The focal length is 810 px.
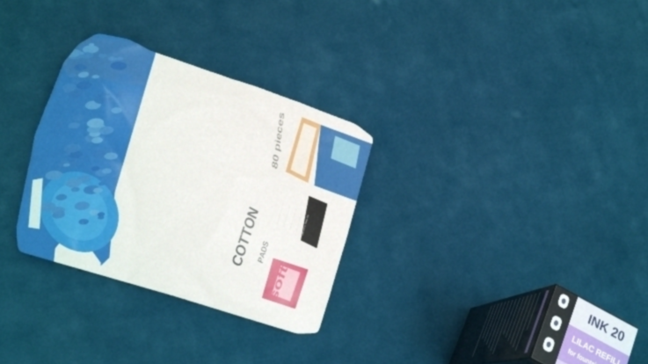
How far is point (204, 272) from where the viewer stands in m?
0.44

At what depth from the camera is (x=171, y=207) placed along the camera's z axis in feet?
1.44

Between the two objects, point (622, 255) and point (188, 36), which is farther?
point (622, 255)

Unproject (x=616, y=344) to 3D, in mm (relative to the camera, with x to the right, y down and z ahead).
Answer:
(139, 77, 382)

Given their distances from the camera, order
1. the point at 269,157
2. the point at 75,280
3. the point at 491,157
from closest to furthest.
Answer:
the point at 75,280 < the point at 269,157 < the point at 491,157

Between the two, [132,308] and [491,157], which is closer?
[132,308]

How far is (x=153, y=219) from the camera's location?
0.43 meters

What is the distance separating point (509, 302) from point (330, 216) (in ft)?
0.36

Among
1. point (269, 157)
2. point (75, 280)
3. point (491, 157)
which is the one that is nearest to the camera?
point (75, 280)

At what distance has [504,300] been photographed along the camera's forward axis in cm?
43.2

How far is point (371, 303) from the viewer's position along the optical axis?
1.512ft

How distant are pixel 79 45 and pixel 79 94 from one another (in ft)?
0.10

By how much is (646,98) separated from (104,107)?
0.36m

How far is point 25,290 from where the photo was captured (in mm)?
417

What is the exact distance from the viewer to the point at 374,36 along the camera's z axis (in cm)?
50.8

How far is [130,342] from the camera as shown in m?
0.42

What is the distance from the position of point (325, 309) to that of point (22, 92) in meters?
0.21

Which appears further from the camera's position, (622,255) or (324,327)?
(622,255)

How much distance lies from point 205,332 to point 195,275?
0.102 feet

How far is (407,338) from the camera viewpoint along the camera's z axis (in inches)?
18.14

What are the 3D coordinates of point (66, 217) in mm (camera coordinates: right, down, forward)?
(-136, 19, 426)

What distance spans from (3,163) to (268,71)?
157 mm

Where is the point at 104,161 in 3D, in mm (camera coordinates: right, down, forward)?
(-119, -11, 437)
